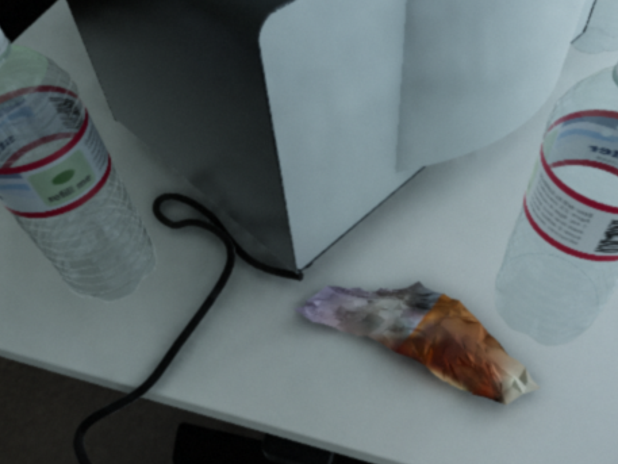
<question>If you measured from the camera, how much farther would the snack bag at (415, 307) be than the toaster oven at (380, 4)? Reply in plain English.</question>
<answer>by 0.083 m</answer>
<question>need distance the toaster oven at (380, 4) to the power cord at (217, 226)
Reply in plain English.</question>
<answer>Straight line: 0.208 m.</answer>
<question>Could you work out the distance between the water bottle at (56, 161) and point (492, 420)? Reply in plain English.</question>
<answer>They're about 0.274 m apart.</answer>
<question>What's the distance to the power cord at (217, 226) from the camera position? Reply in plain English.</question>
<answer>Somewhere near 0.409 m.</answer>
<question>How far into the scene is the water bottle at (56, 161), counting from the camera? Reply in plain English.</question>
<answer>The depth is 0.279 m.</answer>
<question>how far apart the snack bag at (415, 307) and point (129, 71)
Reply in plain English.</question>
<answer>It comes to 0.237 m.</answer>
